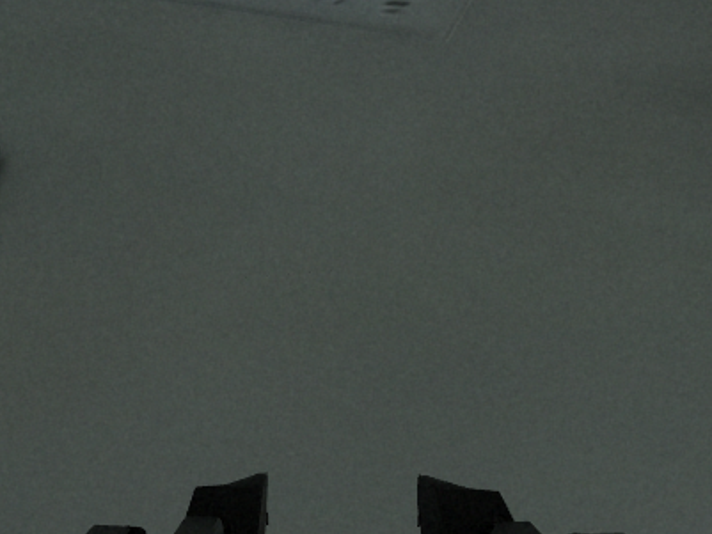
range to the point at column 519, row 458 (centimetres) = 39.4
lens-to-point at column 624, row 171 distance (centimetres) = 52.6
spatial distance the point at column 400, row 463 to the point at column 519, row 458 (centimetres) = 4.4
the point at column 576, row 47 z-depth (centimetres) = 61.7
